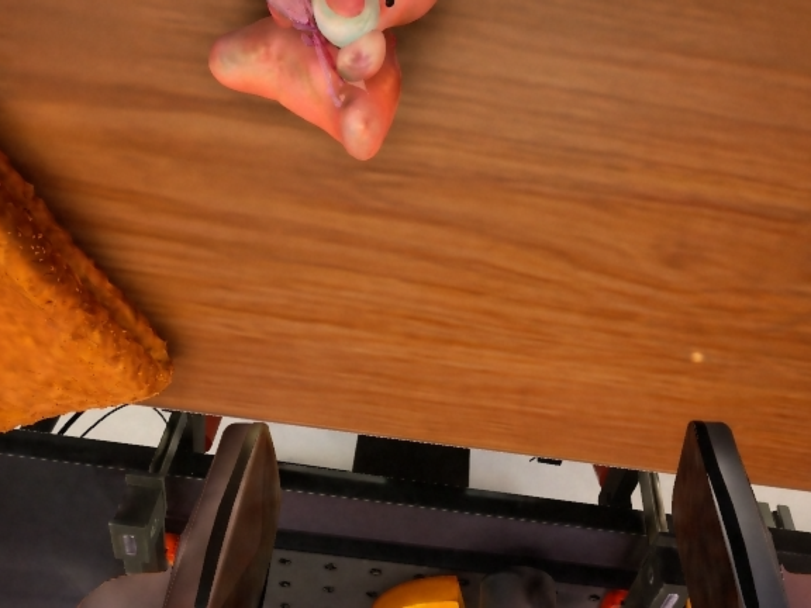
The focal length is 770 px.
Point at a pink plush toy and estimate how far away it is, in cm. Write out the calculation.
Location: (352, 55)
Opposite edges: (247, 25), (401, 81)
Size in pixels = sqrt((401 - 247)**2 + (81 - 25)**2) = 164 px
Physical size ~ 4.3 cm
Depth = focal length * physical size / size in pixels = 770 * 4.3 / 164 = 20.2 cm
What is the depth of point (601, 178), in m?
0.253
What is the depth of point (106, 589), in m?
0.104
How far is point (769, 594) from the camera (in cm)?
10.1
